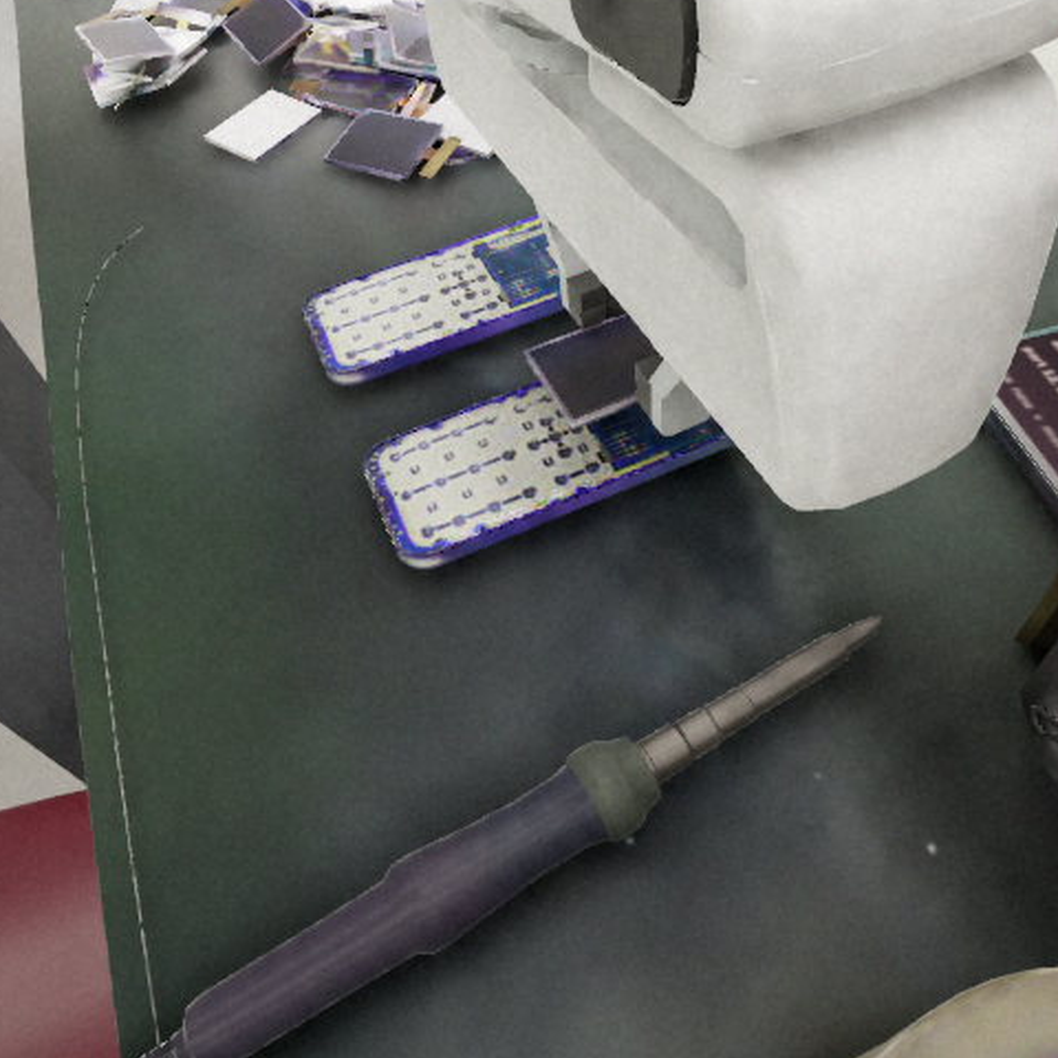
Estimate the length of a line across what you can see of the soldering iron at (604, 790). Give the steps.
Physical size ≈ 18.2 cm
Endpoints: (176, 1057), (883, 617)
Size in pixels = √((883 - 176)² + (1057 - 617)²) = 833 px
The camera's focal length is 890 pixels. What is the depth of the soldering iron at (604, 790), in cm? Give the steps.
Distance = focal length · physical size / size in pixels = 890 · 18.2 / 833 = 19.4 cm
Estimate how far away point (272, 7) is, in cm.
45.8
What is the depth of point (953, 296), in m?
0.135
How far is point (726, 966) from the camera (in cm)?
19.1
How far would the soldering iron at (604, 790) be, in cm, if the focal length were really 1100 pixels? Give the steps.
Distance = focal length · physical size / size in pixels = 1100 · 18.2 / 833 = 24.0 cm
